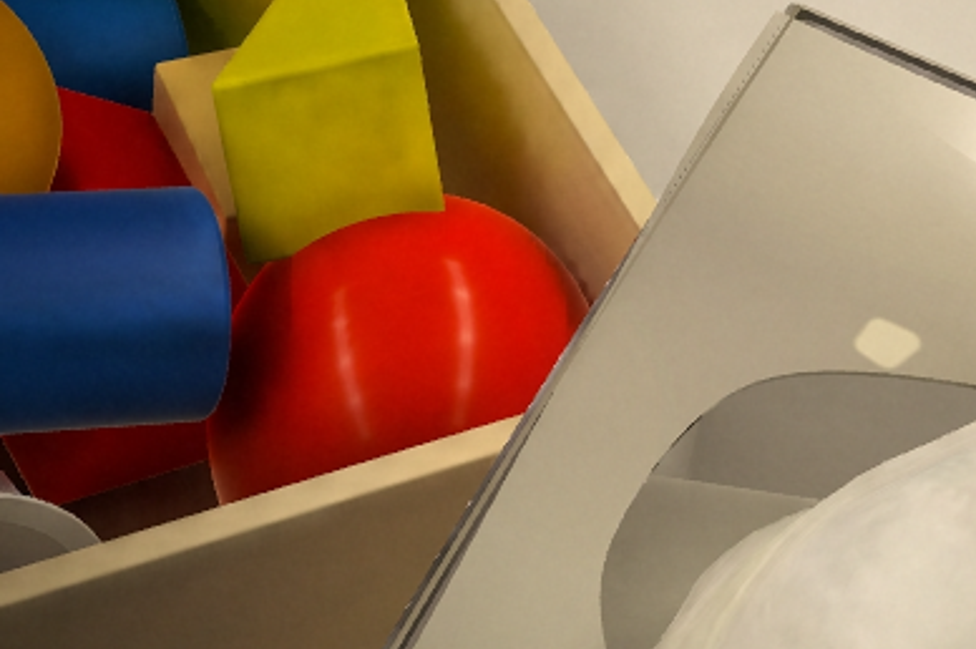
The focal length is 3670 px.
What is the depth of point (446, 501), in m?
0.428
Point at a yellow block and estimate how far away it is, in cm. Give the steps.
Pixel: (348, 41)
Edge pixels: (211, 86), (417, 45)
Apparent size = √((417 − 211)² + (86 − 45)²) = 210 px
Actual size ≈ 2.5 cm
Distance = focal length × actual size / apparent size = 3670 × 2.5 / 210 = 43.7 cm
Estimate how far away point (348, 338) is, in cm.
44.6
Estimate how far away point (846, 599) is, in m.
0.241
